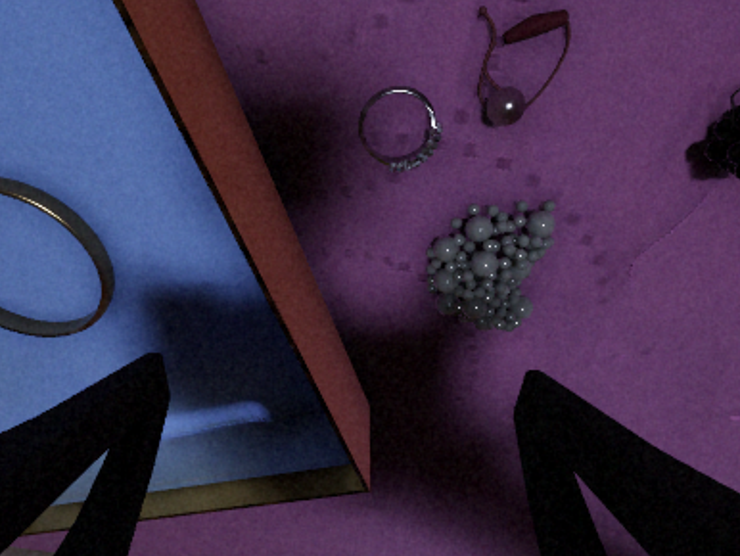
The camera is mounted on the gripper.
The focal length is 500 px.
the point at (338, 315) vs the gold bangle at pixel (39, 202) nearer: the gold bangle at pixel (39, 202)
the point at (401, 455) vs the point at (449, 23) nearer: the point at (449, 23)
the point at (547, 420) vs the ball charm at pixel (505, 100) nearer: the point at (547, 420)
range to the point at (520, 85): 14 cm
